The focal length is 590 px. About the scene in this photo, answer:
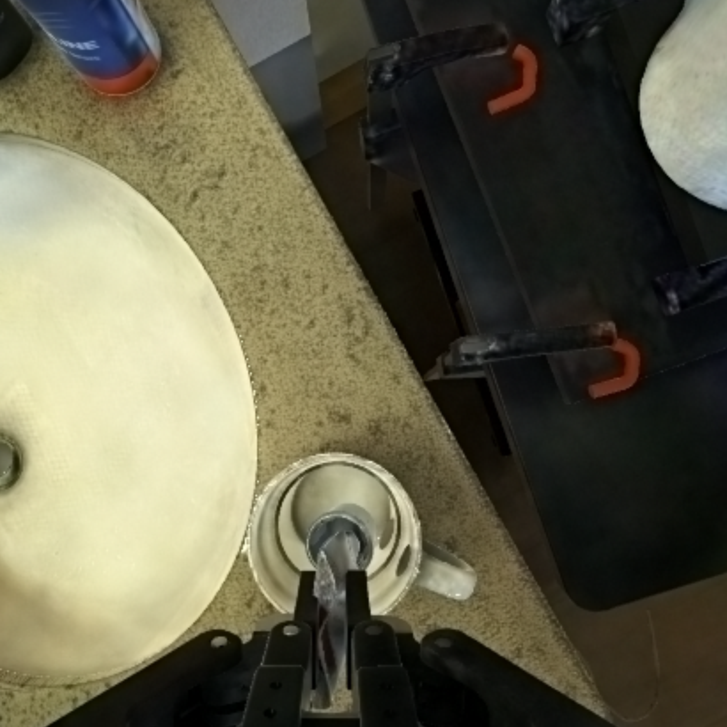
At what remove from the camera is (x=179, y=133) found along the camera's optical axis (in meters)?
0.435

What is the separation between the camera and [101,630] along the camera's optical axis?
1.580 feet

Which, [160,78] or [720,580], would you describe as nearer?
[160,78]

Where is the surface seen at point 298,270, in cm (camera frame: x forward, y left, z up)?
(42.6, 4.8, 6.6)

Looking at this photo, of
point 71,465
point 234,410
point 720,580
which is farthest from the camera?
point 720,580

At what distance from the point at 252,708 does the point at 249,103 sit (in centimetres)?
41.6

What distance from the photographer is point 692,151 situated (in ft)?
1.184

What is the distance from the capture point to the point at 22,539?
1.785ft

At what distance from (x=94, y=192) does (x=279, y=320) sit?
8.37 inches

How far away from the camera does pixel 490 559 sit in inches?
16.03

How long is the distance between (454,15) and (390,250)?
2.972 ft

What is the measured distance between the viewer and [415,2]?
43.3 centimetres

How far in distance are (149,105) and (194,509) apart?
0.334 metres

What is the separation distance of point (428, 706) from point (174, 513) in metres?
0.427

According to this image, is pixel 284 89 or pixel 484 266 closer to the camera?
pixel 484 266

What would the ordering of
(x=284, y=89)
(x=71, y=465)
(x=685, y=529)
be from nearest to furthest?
(x=685, y=529) → (x=71, y=465) → (x=284, y=89)

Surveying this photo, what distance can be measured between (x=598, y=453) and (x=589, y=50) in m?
0.280

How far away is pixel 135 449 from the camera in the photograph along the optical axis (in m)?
0.548

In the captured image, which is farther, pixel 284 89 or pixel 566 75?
pixel 284 89

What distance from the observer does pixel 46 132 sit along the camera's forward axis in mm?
435

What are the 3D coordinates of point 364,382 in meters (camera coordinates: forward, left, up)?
(0.418, 0.000, -0.014)

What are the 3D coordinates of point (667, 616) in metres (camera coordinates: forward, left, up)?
(1.265, -0.649, -0.545)

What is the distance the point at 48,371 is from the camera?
0.559 metres
